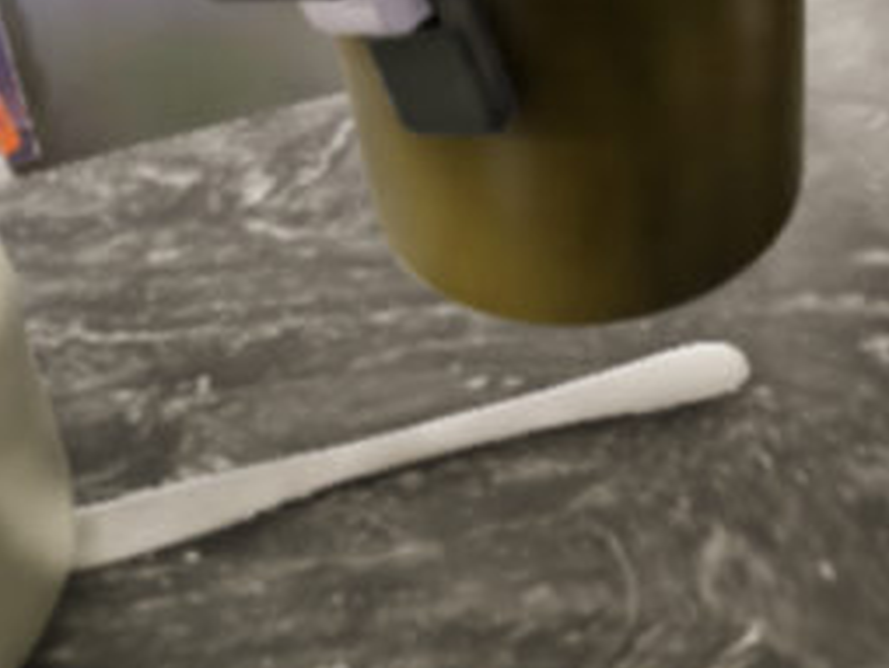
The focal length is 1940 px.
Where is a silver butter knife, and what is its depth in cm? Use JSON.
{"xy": [201, 501], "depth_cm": 50.8}
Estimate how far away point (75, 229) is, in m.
0.591
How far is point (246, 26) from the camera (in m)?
0.852
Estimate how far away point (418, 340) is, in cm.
55.1
